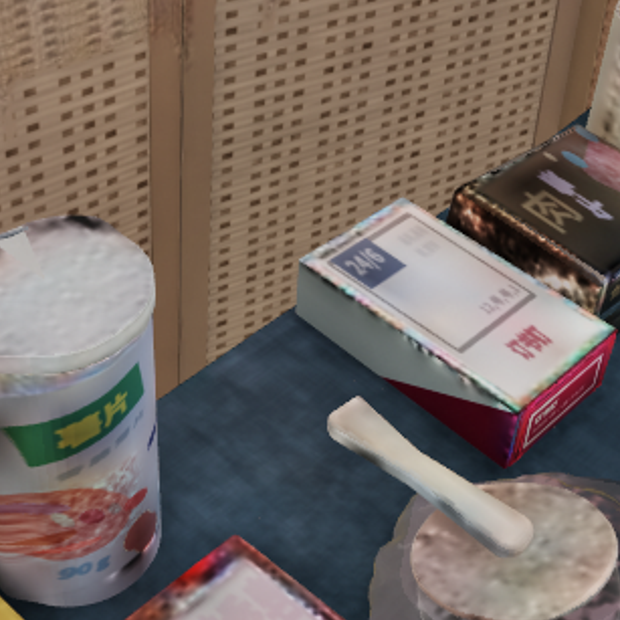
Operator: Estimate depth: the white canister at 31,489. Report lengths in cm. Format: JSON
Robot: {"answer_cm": 36}
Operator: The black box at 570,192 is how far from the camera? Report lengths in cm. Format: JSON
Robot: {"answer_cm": 52}
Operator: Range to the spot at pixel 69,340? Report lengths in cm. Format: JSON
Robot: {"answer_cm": 33}
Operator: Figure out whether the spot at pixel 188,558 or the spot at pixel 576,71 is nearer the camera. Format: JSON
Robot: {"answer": "spot at pixel 188,558"}
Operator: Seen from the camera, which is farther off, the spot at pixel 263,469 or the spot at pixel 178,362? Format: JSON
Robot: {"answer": "spot at pixel 178,362"}
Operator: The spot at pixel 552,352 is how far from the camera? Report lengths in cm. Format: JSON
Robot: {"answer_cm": 47}
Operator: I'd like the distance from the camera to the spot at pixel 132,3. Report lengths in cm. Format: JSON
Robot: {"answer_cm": 94}
